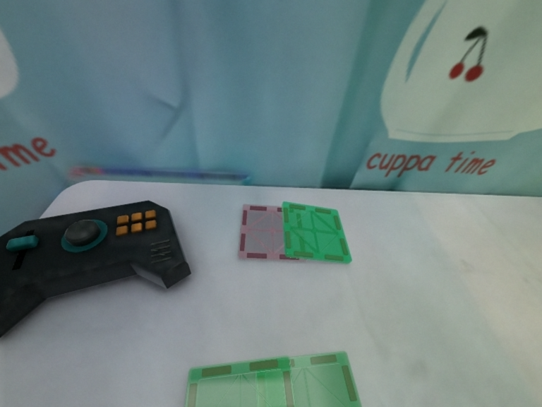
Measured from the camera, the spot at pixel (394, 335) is 19.9 cm away.
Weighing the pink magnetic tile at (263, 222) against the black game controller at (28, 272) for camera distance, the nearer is the black game controller.
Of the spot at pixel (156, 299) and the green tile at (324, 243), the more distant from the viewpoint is the green tile at (324, 243).
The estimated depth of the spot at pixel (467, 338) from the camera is 20.4 cm.
